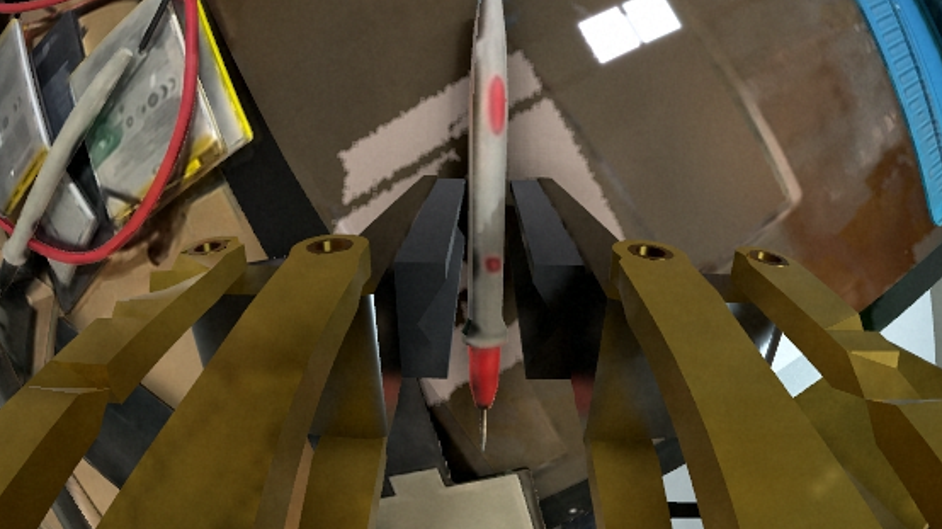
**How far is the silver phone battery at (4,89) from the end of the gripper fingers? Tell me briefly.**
Something like 23.0 centimeters.

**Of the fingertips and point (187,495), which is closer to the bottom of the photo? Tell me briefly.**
Point (187,495) is closer to the bottom edge than the fingertips.

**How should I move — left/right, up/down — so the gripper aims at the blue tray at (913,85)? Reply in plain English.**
19.0 centimeters to the right and 6.4 centimeters up to line up with the blue tray at (913,85).

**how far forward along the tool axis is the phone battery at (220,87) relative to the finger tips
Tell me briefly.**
2.0 centimeters from the fingertips.

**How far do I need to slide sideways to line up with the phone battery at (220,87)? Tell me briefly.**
9.1 centimeters to the left, approximately.

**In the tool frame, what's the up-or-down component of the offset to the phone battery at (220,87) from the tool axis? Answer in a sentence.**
I'd say 4.4 centimeters up.

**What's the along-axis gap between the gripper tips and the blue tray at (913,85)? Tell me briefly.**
2.7 centimeters forward.

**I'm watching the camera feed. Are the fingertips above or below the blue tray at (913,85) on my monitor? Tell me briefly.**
The fingertips appear below the blue tray at (913,85) in the camera image.

